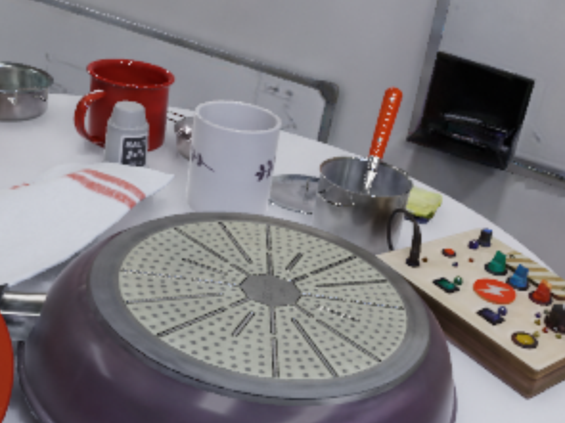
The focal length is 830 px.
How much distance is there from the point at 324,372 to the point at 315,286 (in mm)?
104

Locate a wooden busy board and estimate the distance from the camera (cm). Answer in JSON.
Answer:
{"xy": [472, 267], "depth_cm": 76.0}

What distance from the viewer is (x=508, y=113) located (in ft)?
5.170

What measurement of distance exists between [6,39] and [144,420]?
1.664m

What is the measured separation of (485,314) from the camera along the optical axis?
681 mm

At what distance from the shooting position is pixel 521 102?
155.7 centimetres

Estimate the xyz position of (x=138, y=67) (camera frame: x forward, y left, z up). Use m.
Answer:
(0.982, 0.156, 0.162)

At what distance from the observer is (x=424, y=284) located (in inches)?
28.29

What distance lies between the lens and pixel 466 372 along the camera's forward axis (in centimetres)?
65.8

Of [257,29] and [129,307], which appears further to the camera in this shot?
[257,29]

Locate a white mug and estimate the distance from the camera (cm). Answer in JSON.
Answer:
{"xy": [213, 178], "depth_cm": 81.8}

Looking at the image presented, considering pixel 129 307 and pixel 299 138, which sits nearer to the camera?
pixel 129 307

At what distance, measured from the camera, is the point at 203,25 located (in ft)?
5.935

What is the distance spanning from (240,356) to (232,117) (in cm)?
38.9

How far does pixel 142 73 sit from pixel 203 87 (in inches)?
34.03

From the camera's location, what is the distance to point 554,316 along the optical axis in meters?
0.674

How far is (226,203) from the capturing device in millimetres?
826

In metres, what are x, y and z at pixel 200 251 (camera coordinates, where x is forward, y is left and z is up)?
(0.634, 0.058, -0.030)
